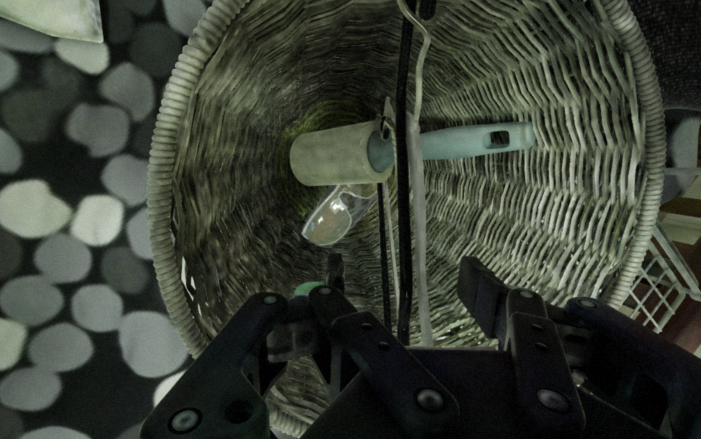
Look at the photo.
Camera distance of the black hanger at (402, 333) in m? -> 0.170
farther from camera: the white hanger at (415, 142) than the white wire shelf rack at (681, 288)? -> no
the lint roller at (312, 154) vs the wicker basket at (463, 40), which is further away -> lint roller
